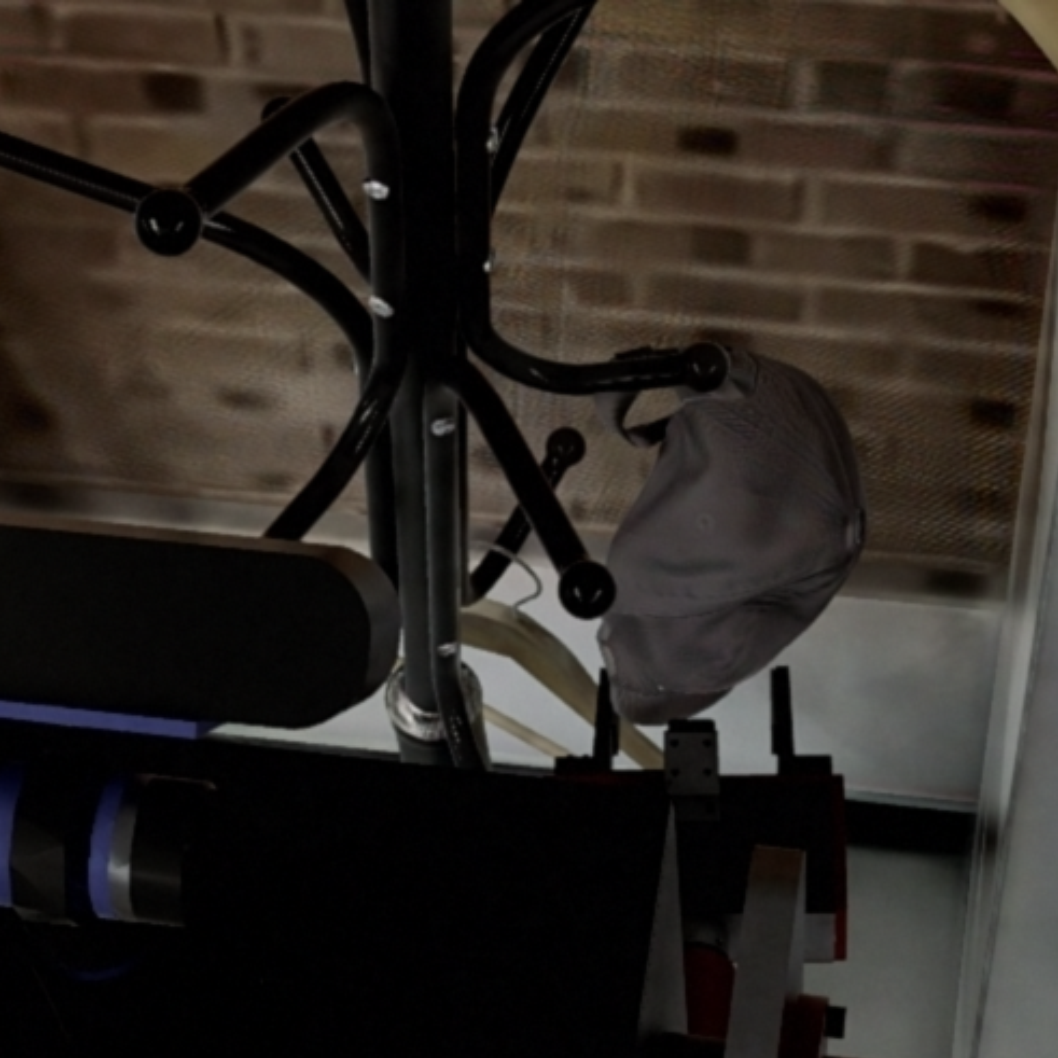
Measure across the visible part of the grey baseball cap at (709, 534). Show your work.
Real size ≈ 11.4 cm
Edge pixels: (614, 536), (865, 533)
Apparent size = √((865 - 614)² + (536 - 533)²) = 251 px
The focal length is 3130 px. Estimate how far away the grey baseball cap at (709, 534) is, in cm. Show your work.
Depth = focal length × real size / apparent size = 3130 × 11.4 / 251 = 142.2 cm
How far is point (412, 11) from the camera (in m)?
1.145
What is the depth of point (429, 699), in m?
1.718
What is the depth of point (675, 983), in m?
1.002
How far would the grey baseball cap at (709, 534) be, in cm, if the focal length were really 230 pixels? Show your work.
Depth = focal length × real size / apparent size = 230 × 11.4 / 251 = 10.4 cm
